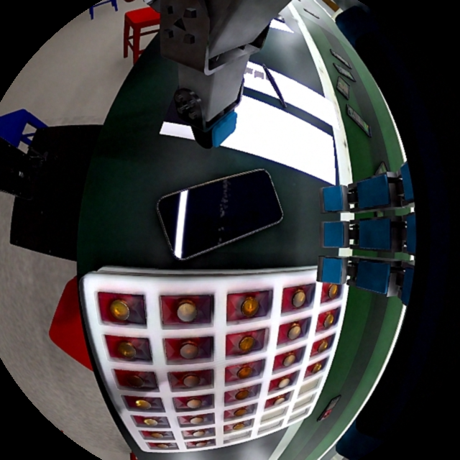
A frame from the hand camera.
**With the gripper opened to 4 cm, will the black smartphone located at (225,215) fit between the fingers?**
No.

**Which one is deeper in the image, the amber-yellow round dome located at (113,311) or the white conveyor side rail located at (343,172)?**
My answer is the white conveyor side rail.

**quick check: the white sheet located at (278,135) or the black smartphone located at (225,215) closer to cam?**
I'd say the black smartphone.

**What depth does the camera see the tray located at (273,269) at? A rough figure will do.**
24 cm.

